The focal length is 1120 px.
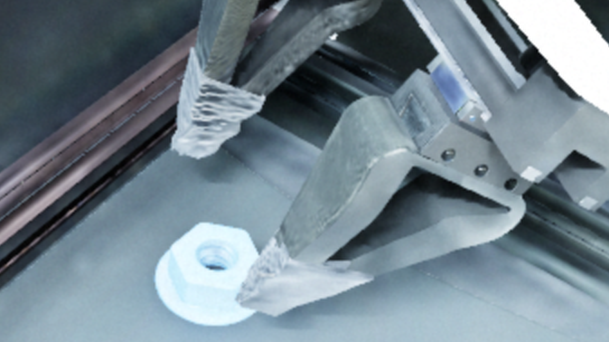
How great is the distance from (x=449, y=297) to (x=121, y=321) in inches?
4.07

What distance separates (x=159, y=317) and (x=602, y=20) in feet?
0.869

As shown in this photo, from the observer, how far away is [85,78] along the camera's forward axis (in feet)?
1.236

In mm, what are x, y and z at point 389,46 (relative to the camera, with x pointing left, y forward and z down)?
(-35, 456, -51)

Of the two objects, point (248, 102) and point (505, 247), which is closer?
point (248, 102)

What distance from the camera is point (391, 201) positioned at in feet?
0.948

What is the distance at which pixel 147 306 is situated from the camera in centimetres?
34.0

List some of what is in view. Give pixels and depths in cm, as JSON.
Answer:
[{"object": "blue toy nut", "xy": [201, 303], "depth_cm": 33.7}]

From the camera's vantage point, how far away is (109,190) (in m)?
0.367

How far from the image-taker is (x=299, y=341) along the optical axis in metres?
0.340

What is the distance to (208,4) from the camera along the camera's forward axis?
1.072 ft

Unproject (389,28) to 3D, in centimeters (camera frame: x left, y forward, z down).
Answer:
(-3.5, 46.5, -6.0)

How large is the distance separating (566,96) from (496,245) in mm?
162

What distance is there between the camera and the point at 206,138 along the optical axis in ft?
1.126

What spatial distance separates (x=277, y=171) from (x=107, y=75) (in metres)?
0.067

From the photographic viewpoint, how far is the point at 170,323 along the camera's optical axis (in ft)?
1.105

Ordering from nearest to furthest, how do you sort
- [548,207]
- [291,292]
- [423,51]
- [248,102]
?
[291,292], [248,102], [548,207], [423,51]

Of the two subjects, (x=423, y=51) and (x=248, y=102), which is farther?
(x=423, y=51)
